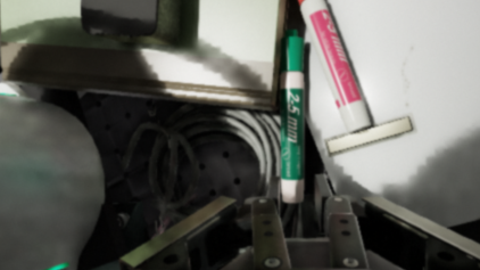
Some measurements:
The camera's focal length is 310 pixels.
the dark grey cable coil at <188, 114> side-to-side offset from the fingertips (inches): left by 3.6
the spot at <3, 9> target offset from fingertips (inches): left by 8.7, up by 4.7, forward by 2.8
fingertips to the dark grey cable coil along approach axis (inches): 3.3
the green marker at <289, 187> offset left or right of the jaws (inches): left by 0.2
the spot at <356, 18> distance from fingertips (inches): 4.8
